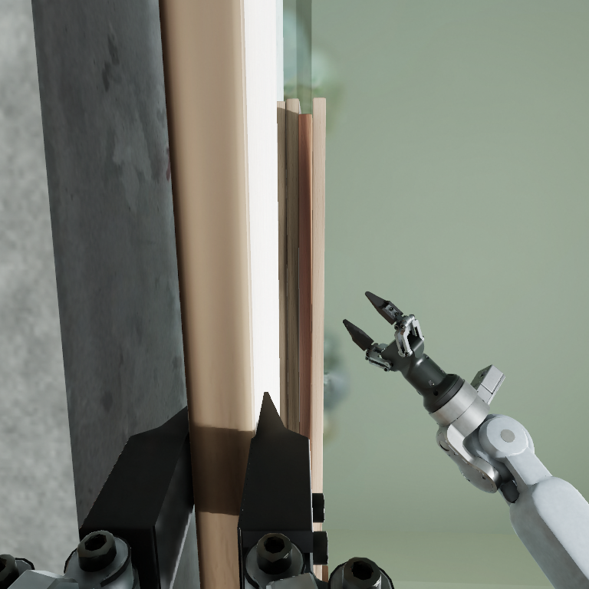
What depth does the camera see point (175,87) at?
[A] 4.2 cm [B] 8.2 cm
B
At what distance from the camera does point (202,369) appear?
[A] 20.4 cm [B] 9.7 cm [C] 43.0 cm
B
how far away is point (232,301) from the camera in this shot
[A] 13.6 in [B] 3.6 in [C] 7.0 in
B
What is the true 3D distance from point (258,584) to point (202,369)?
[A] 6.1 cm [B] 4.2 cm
B
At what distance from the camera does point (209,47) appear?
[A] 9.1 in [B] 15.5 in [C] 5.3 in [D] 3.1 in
D
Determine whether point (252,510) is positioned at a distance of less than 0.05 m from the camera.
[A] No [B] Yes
A
